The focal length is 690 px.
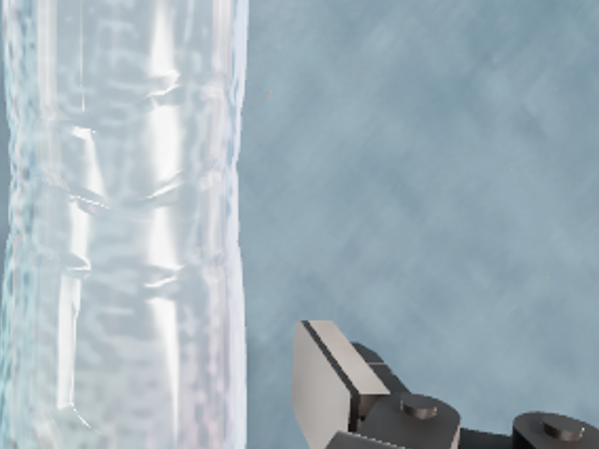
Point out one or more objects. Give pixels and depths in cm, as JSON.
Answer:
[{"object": "clear plastic bottle", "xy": [131, 188], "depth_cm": 12.5}]

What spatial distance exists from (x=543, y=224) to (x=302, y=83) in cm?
7.2

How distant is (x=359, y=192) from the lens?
18.8 centimetres

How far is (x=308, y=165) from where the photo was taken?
0.185 meters

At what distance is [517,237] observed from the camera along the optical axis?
19.8cm

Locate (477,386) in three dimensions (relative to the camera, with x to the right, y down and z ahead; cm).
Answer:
(4.3, 4.2, 19.4)

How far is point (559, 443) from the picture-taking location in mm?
108

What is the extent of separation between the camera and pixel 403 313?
7.48 inches

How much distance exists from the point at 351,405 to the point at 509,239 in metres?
0.093

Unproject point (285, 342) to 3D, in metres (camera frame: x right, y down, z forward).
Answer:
(-0.005, 0.030, 0.182)

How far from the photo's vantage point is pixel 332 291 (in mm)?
186

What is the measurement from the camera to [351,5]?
189 millimetres

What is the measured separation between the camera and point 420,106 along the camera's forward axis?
0.631ft
